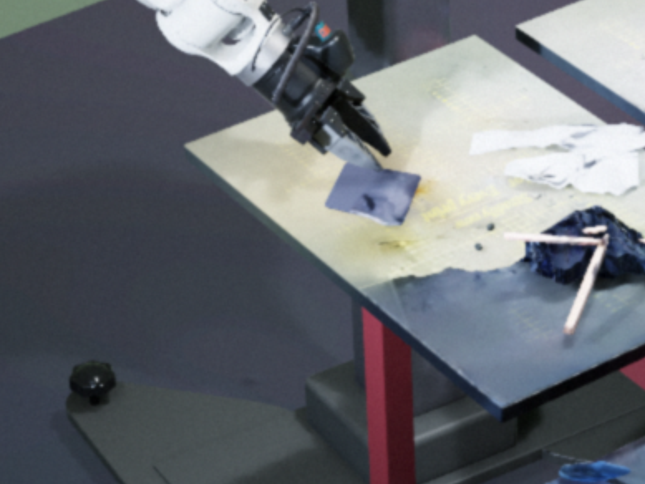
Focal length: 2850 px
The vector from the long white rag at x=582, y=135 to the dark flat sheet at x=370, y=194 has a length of 0.8 ft.
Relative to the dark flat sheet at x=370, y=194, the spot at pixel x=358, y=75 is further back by 1.6 ft.
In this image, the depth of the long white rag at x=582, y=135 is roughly 10.3 ft.
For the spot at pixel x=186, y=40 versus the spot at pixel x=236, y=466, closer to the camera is the spot at pixel x=186, y=40.
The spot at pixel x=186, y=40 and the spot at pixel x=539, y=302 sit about 1.6 ft from each other.
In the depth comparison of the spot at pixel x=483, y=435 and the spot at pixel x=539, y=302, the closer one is the spot at pixel x=539, y=302.
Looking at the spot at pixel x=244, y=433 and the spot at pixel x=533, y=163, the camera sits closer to the spot at pixel x=533, y=163.
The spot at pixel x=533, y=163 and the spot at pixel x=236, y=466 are 3.0 ft apart.
